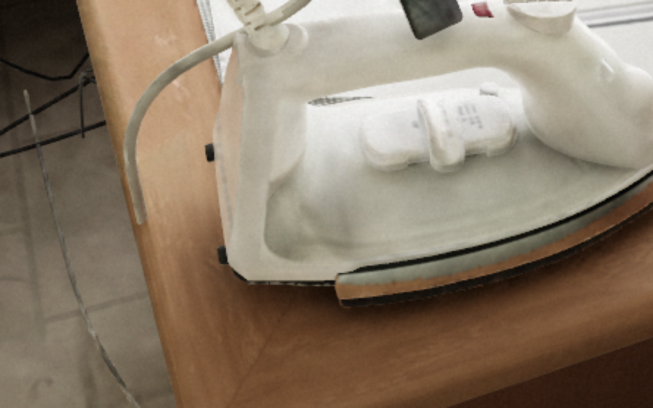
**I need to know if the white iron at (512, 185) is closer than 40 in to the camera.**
yes

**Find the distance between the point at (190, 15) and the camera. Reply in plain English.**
Roughly 27 in.

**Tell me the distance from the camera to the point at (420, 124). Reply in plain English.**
It's roughly 21 in from the lens.

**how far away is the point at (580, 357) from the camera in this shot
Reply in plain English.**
I'd estimate 21 in.

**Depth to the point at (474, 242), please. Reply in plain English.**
Its depth is about 20 in.

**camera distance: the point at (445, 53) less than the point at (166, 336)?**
yes

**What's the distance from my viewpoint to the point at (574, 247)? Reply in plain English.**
Somewhere near 21 in.

